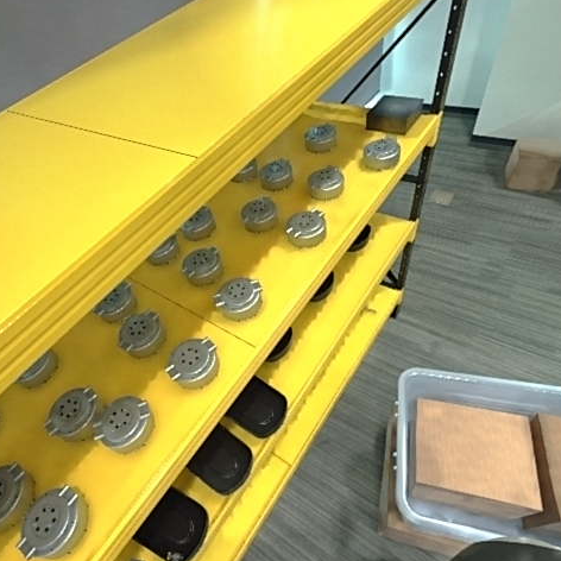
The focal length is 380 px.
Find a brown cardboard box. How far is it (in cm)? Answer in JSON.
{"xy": [455, 443], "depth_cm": 112.2}
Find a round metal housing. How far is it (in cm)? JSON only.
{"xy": [131, 423], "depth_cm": 65.2}
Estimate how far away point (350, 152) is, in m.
1.094
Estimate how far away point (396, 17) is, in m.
0.662
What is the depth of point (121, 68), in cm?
68.6
